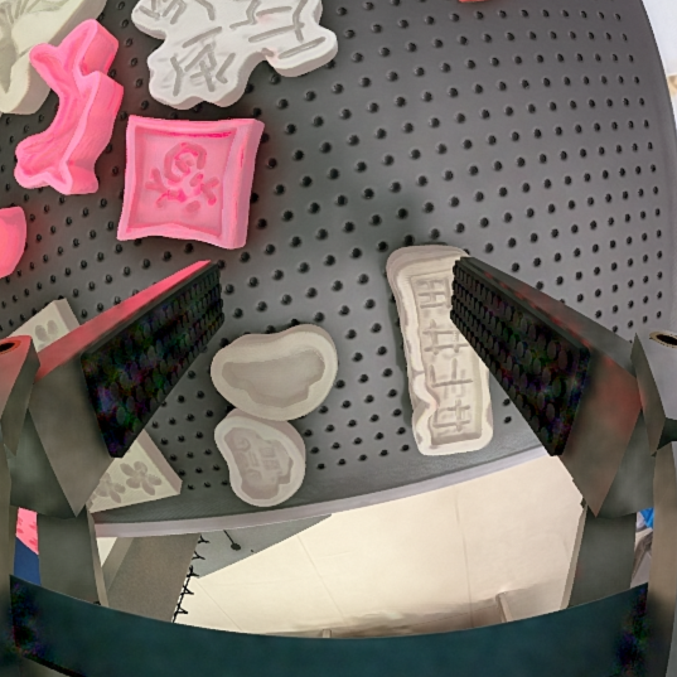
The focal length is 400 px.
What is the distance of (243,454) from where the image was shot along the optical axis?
0.22m

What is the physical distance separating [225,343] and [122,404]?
0.14 metres

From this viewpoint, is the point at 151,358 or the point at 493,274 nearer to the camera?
the point at 151,358

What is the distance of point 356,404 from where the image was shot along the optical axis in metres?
0.22

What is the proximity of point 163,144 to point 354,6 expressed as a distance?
0.11m

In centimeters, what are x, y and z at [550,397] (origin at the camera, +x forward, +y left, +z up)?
(6.2, -3.6, -1.0)

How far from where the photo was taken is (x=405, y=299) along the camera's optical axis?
16.8 cm

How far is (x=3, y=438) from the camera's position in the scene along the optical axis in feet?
0.08

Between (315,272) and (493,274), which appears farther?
(315,272)

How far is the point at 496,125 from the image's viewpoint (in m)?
0.16

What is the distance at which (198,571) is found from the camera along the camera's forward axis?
103.4 cm

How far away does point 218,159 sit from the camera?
159 millimetres

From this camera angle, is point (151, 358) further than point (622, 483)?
Yes

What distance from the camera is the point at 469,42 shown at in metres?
0.15

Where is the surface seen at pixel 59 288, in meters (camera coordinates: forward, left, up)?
(0.191, 0.160, 0.029)

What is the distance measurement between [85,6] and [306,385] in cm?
23.3

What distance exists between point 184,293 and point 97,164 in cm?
13.8
